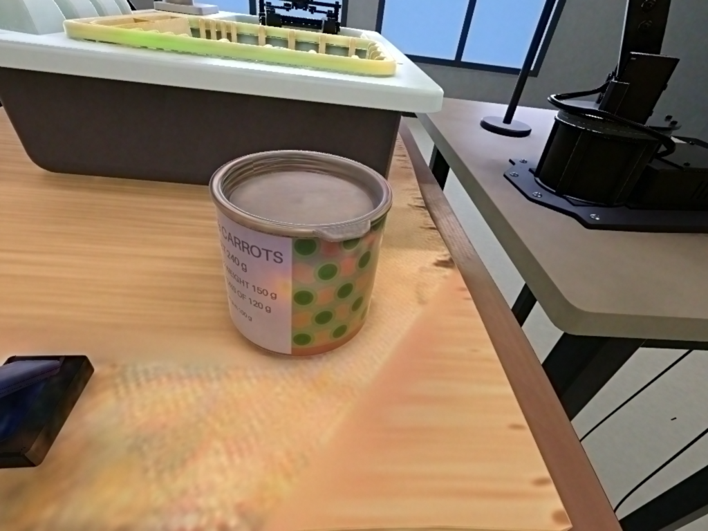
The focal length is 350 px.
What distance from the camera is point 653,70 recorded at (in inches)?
10.55

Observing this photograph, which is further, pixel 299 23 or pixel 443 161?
pixel 443 161

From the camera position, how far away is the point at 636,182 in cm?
33.6

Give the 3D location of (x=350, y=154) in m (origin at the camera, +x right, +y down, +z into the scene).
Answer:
(-0.002, -0.072, 0.227)

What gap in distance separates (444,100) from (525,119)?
15.0 cm

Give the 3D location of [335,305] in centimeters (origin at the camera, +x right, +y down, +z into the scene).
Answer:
(-0.7, 1.5, 12.7)

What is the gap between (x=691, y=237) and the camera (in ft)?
1.034

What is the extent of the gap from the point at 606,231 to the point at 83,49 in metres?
0.383

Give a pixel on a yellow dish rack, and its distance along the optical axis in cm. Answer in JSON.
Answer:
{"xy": [178, 40], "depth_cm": 18.5}

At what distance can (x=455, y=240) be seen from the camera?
0.827 ft

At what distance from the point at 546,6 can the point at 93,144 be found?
0.534 m

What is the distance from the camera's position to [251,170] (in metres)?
0.142

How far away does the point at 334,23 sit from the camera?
0.432 meters

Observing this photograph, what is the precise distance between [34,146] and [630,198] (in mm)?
484

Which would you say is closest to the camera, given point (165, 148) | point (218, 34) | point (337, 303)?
point (337, 303)

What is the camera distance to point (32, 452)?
97mm

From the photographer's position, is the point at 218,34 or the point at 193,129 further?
the point at 218,34

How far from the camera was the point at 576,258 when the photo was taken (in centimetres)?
26.4
